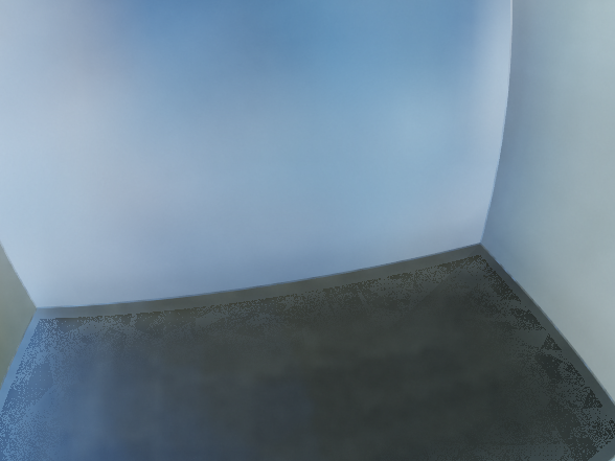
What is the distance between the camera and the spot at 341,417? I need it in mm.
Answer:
around 354 mm
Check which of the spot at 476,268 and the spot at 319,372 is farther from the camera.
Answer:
the spot at 476,268
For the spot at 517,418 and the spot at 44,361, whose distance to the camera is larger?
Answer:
the spot at 44,361
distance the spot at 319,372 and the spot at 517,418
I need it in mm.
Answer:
around 253 mm
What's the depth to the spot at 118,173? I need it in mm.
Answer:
around 399 mm
